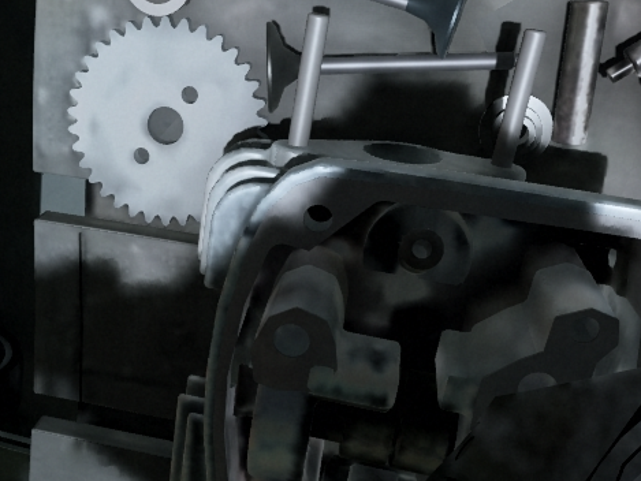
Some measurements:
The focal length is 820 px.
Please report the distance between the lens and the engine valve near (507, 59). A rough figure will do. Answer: 0.25 metres.
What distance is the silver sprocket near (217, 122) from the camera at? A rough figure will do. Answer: 0.26 metres.
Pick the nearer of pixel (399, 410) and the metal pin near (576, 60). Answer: Pixel (399, 410).
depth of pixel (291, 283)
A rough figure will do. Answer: 0.19 metres.
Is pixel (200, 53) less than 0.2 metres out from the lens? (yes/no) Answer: No.
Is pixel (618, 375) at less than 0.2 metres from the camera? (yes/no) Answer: Yes.
